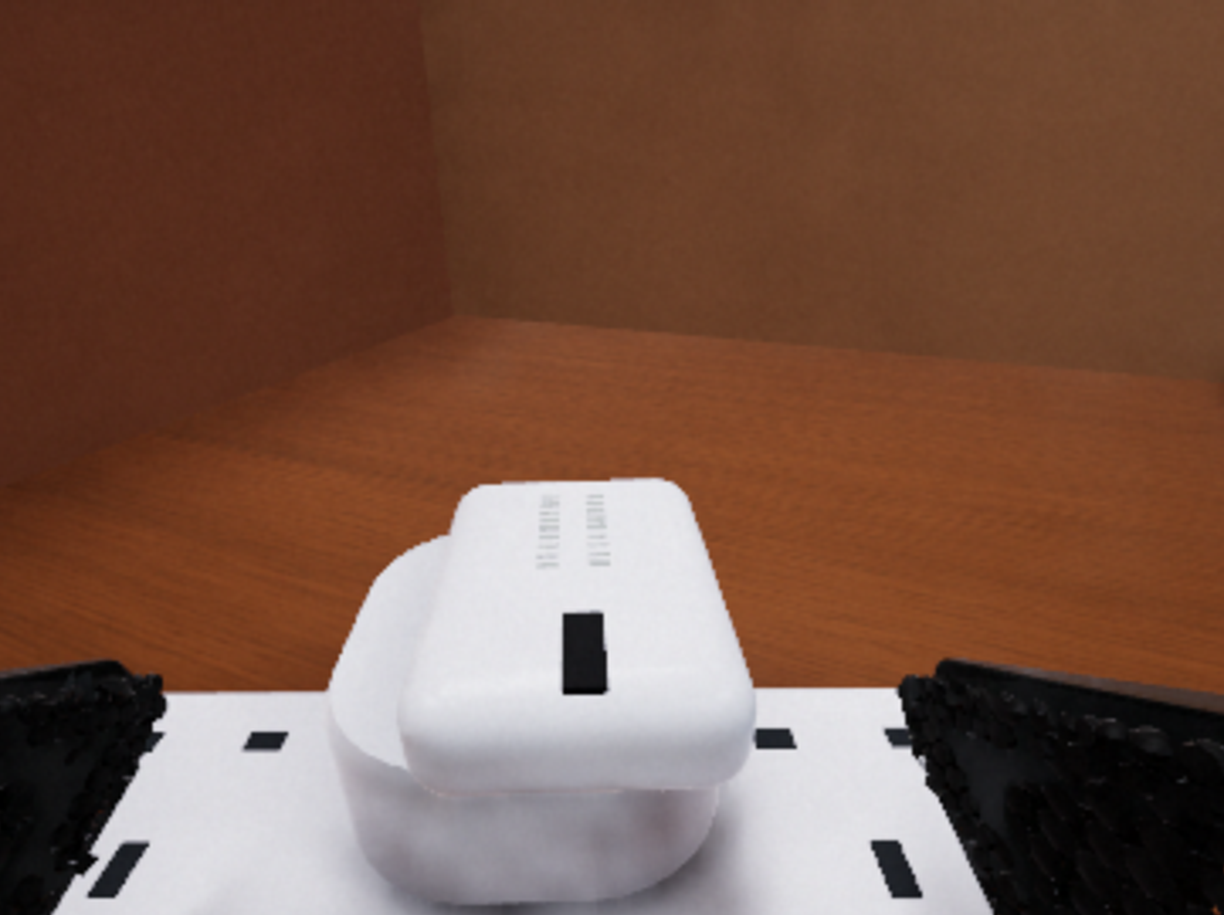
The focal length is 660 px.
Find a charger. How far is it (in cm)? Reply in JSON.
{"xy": [550, 750], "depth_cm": 6.9}
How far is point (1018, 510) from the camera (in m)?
0.231
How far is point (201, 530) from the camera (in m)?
0.235
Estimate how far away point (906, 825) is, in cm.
9.6
